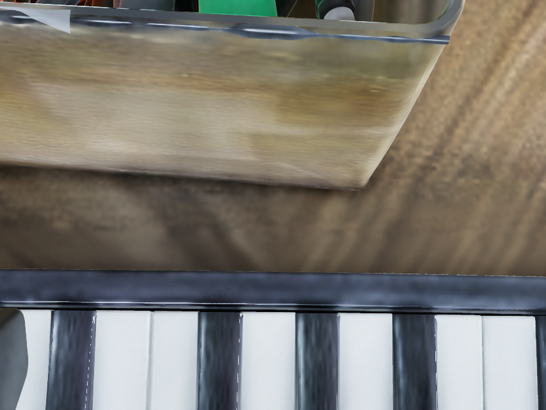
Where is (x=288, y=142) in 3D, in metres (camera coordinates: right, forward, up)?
(0.004, 0.174, 0.014)

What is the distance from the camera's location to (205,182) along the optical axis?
0.219 meters

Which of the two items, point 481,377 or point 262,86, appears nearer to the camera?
point 262,86

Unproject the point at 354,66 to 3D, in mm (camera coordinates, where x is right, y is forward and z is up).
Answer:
(14, 126, 23)

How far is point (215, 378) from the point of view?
16.6cm

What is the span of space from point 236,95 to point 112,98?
2.6cm

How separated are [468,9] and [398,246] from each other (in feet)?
0.251

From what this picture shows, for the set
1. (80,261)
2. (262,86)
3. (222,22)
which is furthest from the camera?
(80,261)

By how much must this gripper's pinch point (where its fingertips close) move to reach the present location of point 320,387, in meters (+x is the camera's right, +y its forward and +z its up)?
(0.003, 0.056, -0.019)

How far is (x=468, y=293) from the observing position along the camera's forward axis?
0.574 feet

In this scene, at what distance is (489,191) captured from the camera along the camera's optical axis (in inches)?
8.69

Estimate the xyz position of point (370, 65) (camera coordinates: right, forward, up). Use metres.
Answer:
(0.016, 0.125, 0.023)

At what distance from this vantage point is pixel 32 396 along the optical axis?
168 mm

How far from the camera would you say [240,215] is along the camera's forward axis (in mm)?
218

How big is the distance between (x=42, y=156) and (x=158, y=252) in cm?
4.1

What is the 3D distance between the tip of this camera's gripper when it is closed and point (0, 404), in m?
0.045

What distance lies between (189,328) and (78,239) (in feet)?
0.200

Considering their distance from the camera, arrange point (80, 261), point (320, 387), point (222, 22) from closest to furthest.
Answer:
1. point (222, 22)
2. point (320, 387)
3. point (80, 261)

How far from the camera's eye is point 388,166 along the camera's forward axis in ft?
0.726

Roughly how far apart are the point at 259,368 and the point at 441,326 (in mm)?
43

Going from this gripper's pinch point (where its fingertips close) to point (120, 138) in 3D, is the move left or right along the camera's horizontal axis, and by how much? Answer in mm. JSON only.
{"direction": "left", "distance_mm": 44}

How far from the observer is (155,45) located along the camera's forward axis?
0.121 m

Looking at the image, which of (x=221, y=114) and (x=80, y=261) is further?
(x=80, y=261)

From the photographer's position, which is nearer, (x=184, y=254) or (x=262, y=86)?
(x=262, y=86)

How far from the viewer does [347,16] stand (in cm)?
15.5

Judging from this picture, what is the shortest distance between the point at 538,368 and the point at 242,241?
0.087 metres

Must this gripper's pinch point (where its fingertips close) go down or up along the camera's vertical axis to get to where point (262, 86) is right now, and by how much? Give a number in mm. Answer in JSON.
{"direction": "up", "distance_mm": 43}
